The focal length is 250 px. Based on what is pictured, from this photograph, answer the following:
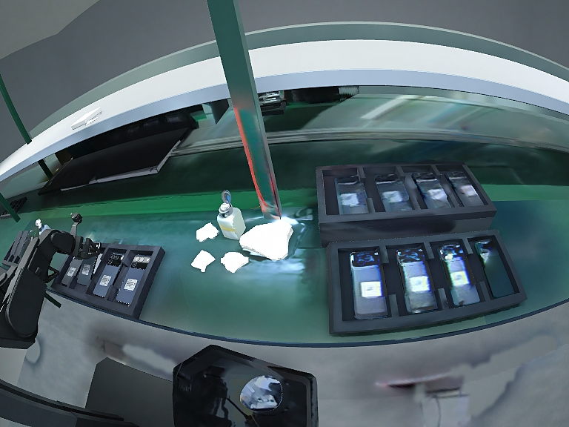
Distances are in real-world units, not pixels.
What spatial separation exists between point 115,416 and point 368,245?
4.001ft

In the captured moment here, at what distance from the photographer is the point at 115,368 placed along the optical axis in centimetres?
84.0

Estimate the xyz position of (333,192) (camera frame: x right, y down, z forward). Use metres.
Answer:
(0.131, -0.056, 0.650)

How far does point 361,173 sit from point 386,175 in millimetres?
78

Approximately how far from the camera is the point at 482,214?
1.621 feet

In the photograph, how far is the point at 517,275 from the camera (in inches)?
15.90

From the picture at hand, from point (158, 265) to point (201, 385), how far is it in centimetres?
43.8

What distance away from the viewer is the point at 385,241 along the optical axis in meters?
0.560

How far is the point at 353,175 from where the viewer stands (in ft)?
2.263

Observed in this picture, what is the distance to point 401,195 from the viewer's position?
59.4cm

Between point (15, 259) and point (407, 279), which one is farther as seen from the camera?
point (15, 259)

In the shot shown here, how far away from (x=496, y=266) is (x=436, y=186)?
27.6 centimetres

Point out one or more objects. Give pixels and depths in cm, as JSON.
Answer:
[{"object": "dark grey phone tray", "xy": [123, 308], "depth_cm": 51.5}]

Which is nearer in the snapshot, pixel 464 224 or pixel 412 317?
pixel 412 317

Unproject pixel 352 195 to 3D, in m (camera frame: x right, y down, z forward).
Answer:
(0.174, -0.047, 0.620)

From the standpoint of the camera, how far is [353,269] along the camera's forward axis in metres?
0.538

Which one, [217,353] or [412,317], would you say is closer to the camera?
[412,317]

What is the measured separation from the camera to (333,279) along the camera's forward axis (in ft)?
1.685
